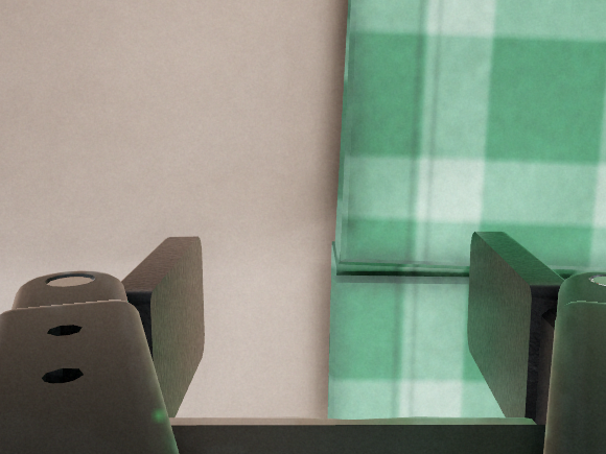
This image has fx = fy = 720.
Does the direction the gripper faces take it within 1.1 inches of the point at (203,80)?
Nope.
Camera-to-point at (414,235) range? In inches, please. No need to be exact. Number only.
6
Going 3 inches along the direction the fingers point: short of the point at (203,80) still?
Nope.
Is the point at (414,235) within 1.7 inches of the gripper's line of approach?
Yep.
